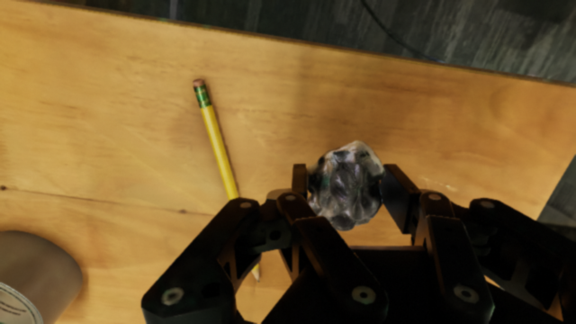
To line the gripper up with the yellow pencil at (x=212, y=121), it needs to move 85 mm left.
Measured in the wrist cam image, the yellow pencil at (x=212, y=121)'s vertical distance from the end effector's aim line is 19 mm up.
